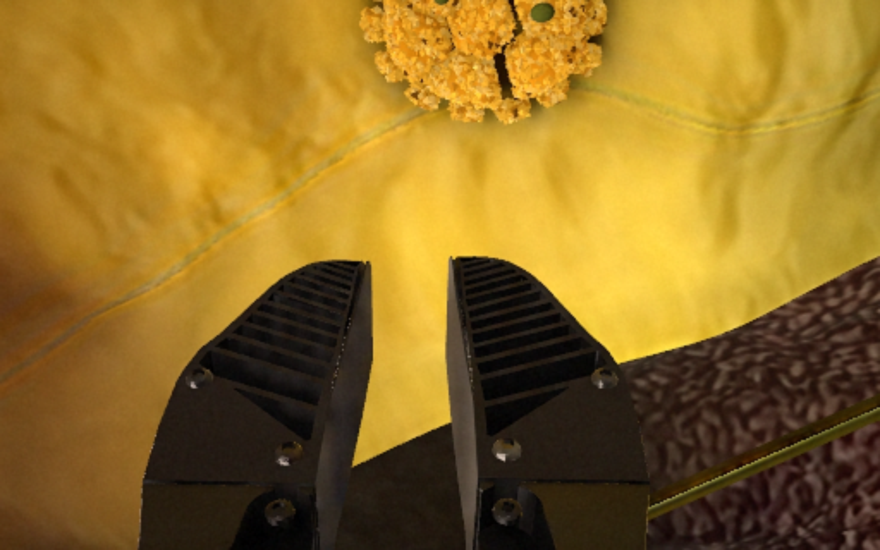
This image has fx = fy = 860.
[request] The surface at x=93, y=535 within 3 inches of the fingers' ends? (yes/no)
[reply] No.
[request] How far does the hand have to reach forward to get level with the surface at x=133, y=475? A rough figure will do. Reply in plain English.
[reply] Looks like 2 inches.
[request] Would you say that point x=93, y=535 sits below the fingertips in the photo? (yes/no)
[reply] Yes.
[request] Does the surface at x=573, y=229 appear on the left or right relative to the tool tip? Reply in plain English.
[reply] Right, I think.
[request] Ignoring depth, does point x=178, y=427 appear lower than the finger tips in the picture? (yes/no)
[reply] Yes.
